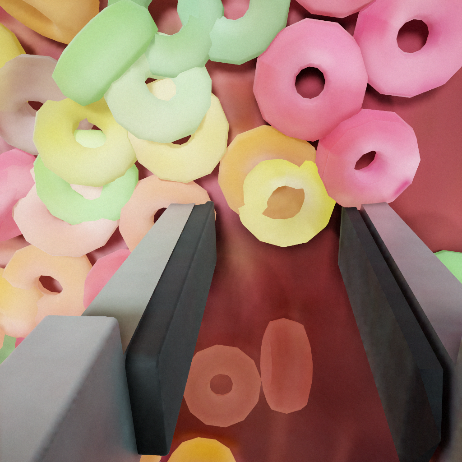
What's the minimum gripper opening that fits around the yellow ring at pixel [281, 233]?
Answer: 0.6 in
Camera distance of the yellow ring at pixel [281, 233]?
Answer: 3.1 in
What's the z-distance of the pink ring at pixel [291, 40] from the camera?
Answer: 2.6 in
